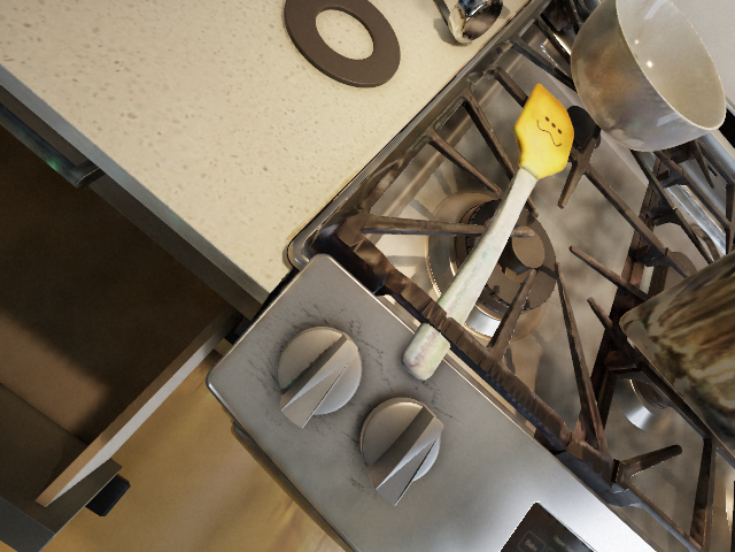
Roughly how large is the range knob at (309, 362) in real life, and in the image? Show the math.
Actual span ≈ 5.1 cm
Opposite edges: (295, 335), (335, 410)
Span in the image = sqrt((335 - 295)^2 + (410 - 335)^2) = 85 px
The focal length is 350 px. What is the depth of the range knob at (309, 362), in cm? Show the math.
Depth = focal length * actual span / span in the image = 350 * 5.1 / 85 = 21.0 cm
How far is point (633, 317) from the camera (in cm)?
29.4
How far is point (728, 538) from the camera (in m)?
0.407
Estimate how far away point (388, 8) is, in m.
0.369
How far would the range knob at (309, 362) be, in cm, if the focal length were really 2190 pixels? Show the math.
Depth = focal length * actual span / span in the image = 2190 * 5.1 / 85 = 131.4 cm
